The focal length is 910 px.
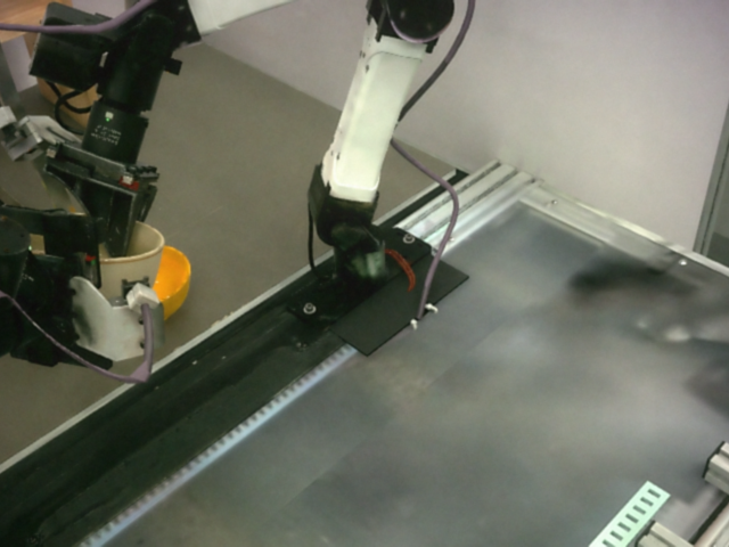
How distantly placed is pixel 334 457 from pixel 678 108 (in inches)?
22.30

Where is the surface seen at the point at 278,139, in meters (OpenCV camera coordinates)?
(-0.132, -0.205, 1.385)

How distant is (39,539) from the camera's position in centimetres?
86.7

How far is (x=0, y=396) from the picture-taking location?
1.015 m

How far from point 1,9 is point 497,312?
2.688 feet

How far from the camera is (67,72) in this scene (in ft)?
2.802

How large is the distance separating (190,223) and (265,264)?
0.474ft

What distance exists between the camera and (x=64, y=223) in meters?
0.739

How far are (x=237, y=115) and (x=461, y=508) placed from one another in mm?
800

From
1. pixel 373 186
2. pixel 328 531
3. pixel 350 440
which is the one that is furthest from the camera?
pixel 373 186

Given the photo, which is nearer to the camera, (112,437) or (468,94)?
(112,437)

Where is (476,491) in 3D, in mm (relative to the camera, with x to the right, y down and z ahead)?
(109, 213, 888)

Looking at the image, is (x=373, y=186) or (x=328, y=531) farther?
(x=373, y=186)

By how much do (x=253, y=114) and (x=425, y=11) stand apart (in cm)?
61.7

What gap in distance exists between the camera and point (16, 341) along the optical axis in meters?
0.705

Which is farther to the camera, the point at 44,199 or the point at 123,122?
the point at 44,199

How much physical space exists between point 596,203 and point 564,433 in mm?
408

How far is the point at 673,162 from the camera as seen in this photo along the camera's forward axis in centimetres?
111.0

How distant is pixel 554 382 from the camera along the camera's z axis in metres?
0.989

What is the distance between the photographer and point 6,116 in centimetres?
89.0

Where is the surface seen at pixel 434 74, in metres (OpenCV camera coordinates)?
(0.073, -0.208, 0.953)

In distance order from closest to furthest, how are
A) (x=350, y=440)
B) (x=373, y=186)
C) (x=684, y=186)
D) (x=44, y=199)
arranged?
(x=350, y=440), (x=373, y=186), (x=684, y=186), (x=44, y=199)

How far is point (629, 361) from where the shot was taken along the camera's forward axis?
1.007 metres
